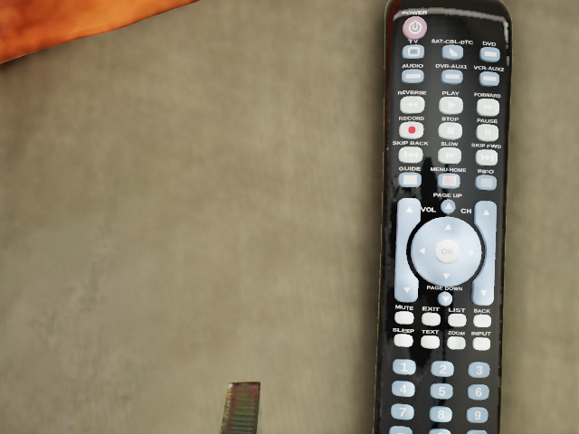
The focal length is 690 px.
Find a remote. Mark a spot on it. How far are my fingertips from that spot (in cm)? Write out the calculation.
Where the fingertips would meet: pixel (418, 400), depth ~ 16.6 cm
Remote: pixel (450, 375), depth ~ 25.8 cm
Forward = object depth - fingertip depth = 25.8 - 16.6 = 9.2 cm
Right of the fingertips ~ 2.9 cm
Down from the fingertips ~ 1.5 cm
Straight-line distance = sqrt(forward**2 + right**2 + down**2) = sqrt(9.2**2 + 2.9**2 + 1.5**2) = 9.8 cm
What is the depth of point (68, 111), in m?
0.28
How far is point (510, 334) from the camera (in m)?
0.28
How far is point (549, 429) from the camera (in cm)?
28.2
